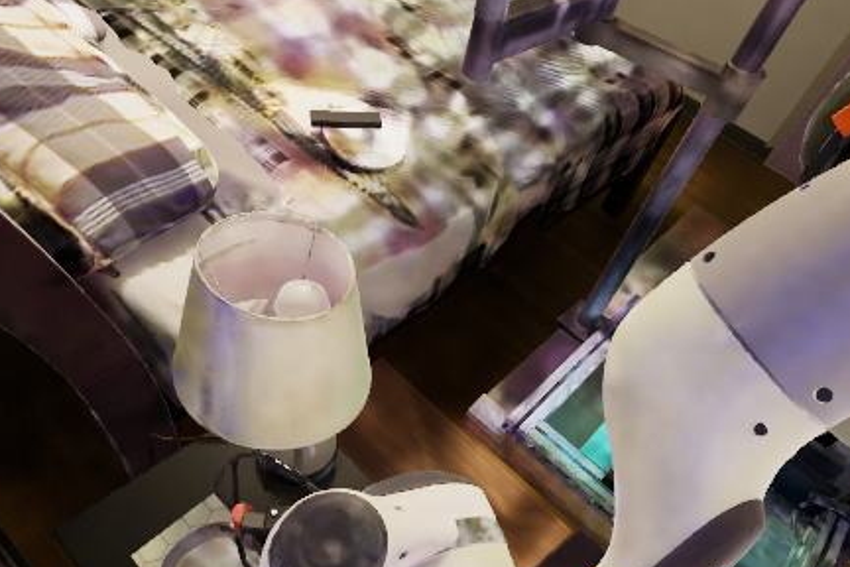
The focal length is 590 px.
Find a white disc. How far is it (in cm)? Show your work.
Location: (388, 148)
Endpoints: (325, 137), (408, 137)
Size in pixels = 408 - 325 = 83 px
Physical size ≈ 20.2 cm
Distance = focal length · physical size / size in pixels = 590 · 20.2 / 83 = 143.6 cm
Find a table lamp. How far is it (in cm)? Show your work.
Location: (286, 390)
Endpoints: (181, 325), (369, 362)
Size in pixels = √((369 - 181)² + (362 - 325)²) = 192 px
Physical size ≈ 20.1 cm
Distance = focal length · physical size / size in pixels = 590 · 20.1 / 192 = 61.8 cm
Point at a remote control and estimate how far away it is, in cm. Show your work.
Location: (333, 119)
Endpoints: (311, 118), (381, 120)
Size in pixels = √((381 - 311)² + (120 - 118)²) = 70 px
Physical size ≈ 16.5 cm
Distance = focal length · physical size / size in pixels = 590 · 16.5 / 70 = 139.1 cm
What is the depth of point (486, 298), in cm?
212.5
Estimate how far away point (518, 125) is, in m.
1.596
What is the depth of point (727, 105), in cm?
73.7
